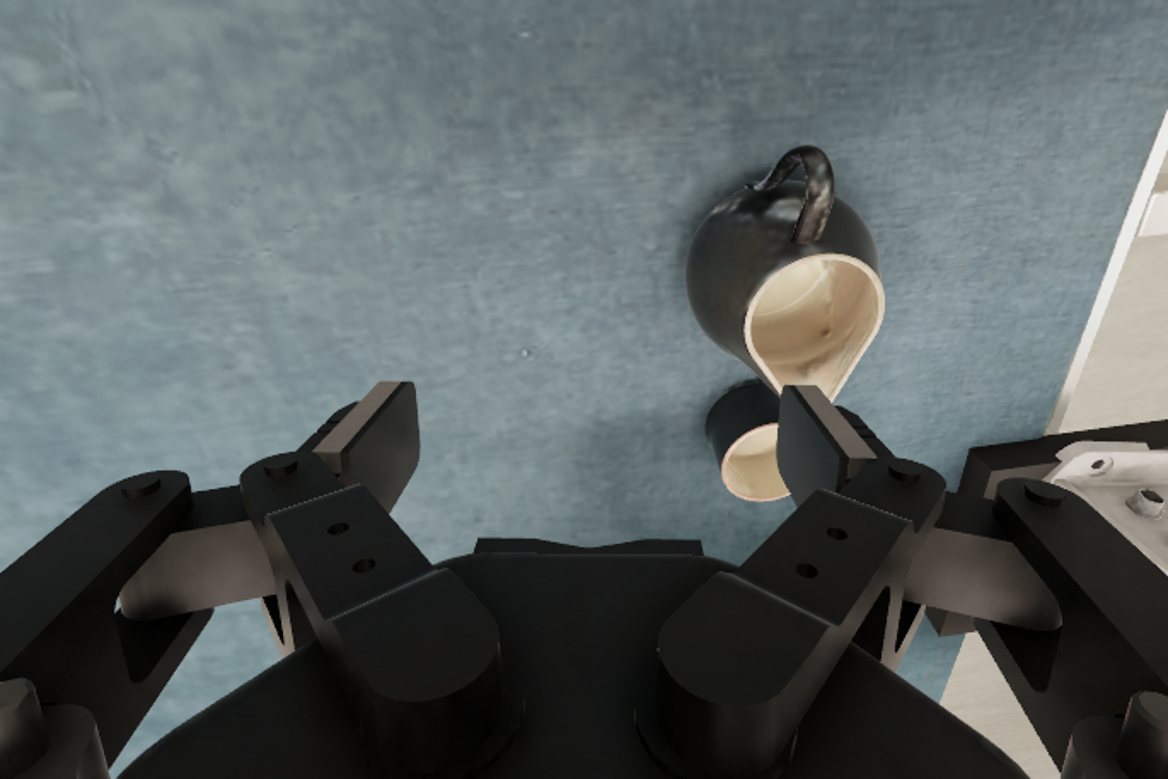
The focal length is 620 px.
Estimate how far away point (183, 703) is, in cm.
44.9
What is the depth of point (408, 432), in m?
0.140
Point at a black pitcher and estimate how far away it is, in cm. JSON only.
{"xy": [793, 280], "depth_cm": 32.9}
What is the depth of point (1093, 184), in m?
0.325
